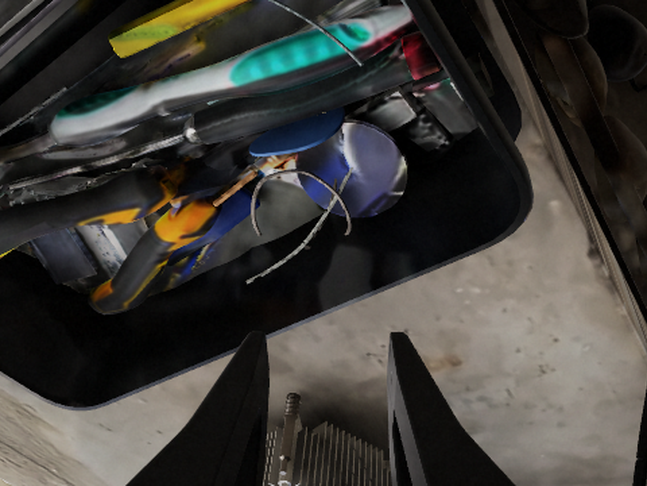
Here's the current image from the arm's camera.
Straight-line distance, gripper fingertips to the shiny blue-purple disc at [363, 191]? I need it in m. About 0.081 meters
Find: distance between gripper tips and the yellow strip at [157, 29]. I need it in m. About 0.104 meters
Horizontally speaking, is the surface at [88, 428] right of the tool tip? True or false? False
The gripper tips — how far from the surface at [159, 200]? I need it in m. About 0.087 meters
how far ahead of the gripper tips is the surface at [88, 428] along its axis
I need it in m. About 0.117 meters
